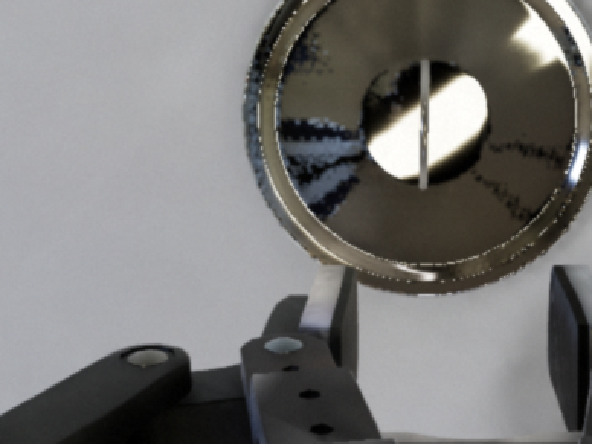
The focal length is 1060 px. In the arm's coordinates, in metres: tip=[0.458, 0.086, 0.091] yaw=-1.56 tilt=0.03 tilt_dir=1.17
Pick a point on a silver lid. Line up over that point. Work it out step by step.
Silver lid: at (426, 93)
Spot straight below the gripper: (449, 196)
Offset right in the image ≈ -0.007 m
Offset up in the image ≈ 0.030 m
Image right, in the arm's axes = (cos(yaw), sin(yaw)) = (cos(-1.56), sin(-1.56)) = (0.011, -1.000)
Image up, in the arm's axes = (-sin(yaw), cos(yaw)) = (1.000, 0.011)
Move = offset right · image right + offset up · image up = -0.007 · (0.011, -1.000) + 0.030 · (1.000, 0.011) = (0.030, 0.007) m
Target = tip + move = (0.458, 0.086) + (0.030, 0.007) = (0.488, 0.093) m
Length of the move = √(0.030² + 0.007²) = 0.031 m
Lined up already (within 0.02 m)? 0.031 ≥ 0.02, so no
